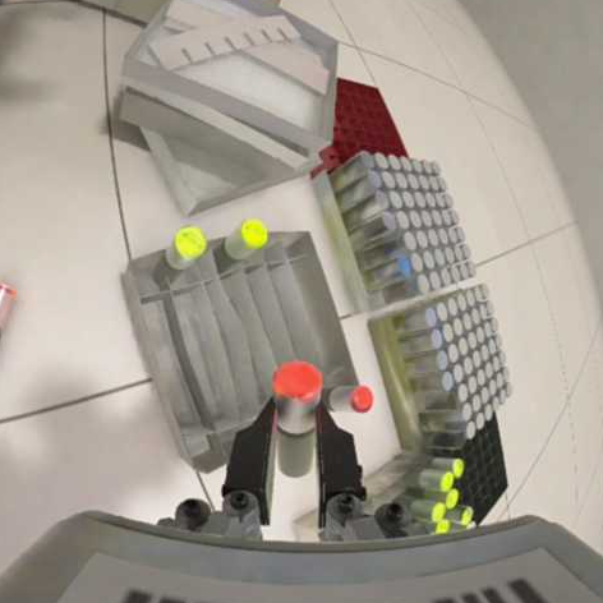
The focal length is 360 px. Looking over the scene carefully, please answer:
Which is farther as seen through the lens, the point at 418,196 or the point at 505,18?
the point at 505,18

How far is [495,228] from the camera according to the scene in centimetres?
61.1

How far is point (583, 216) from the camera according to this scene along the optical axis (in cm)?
116.0

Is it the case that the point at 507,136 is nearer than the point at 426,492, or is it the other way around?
the point at 426,492

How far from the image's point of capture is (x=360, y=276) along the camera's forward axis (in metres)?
0.34

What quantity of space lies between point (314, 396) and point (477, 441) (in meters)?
0.37

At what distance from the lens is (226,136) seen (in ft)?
0.81

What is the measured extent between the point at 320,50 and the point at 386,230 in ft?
0.65

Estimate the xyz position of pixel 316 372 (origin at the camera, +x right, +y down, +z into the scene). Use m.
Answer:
(0.006, 0.029, 0.143)

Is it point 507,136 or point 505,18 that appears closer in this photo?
point 507,136

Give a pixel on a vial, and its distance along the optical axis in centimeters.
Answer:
(192, 245), 19.9 centimeters

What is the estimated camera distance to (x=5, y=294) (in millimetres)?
180

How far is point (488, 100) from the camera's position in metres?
0.84

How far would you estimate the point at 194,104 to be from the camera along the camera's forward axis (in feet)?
0.71

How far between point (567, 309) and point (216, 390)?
973 millimetres

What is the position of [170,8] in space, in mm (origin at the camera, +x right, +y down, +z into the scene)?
(-104, -225, 201)

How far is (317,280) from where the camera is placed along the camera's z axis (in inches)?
11.96

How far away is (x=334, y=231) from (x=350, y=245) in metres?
0.03
